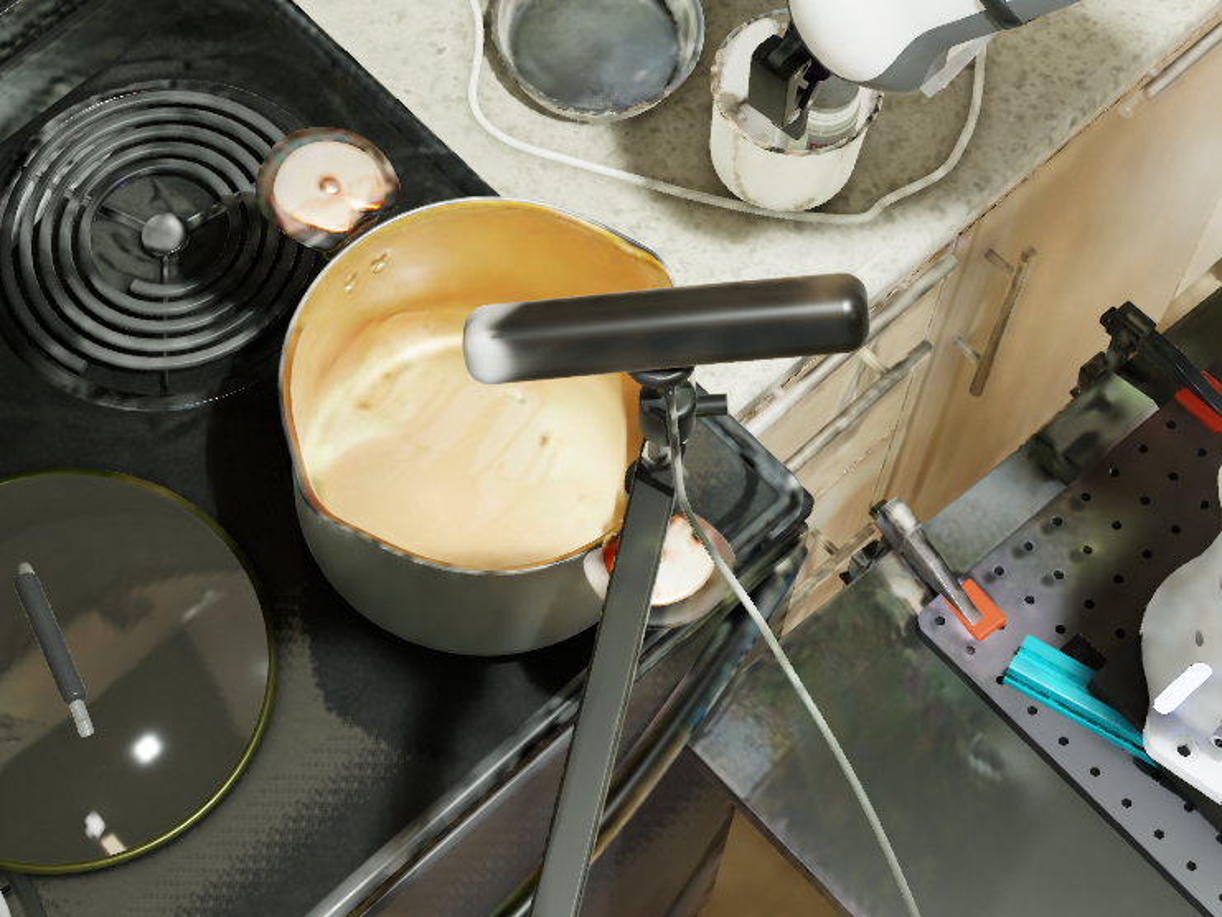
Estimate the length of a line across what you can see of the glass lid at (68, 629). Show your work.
Real span ≈ 24.6 cm
Edges: (38, 873), (89, 468)
Apparent span = sqrt((89 - 38)^2 + (873 - 468)^2) = 408 px
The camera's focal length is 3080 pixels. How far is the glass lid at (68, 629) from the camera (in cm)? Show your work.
Depth = focal length * real span / apparent span = 3080 * 24.6 / 408 = 185.7 cm
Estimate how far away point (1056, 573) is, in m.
1.871
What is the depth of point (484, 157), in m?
1.944
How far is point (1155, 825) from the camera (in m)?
1.796
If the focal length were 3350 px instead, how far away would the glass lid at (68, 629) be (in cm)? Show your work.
Depth = focal length * real span / apparent span = 3350 * 24.6 / 408 = 202.0 cm
